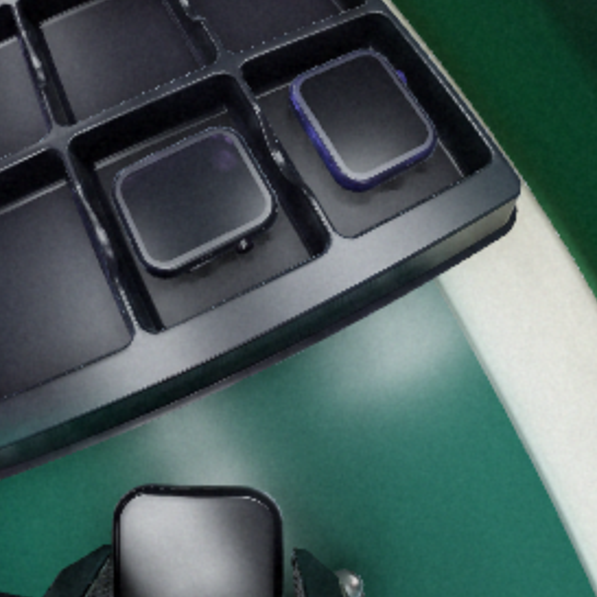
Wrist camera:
Operator: Distance from the point at column 20, row 453 to the point at column 399, row 252, in cm? Use a full sentence.
Robot: As the crow flies, the point at column 399, row 252 to the point at column 20, row 453 is 12.6 cm.
Operator: Checking: how far is the point at column 44, row 434 from the point at column 392, row 335, in cm? Use a full sentence.
Robot: In the real scene, the point at column 44, row 434 and the point at column 392, row 335 are separated by 10.7 cm, point to point.
Operator: Is the point at column 219, row 184 located more distant from the camera compared to the point at column 44, row 434?
Robot: Yep.
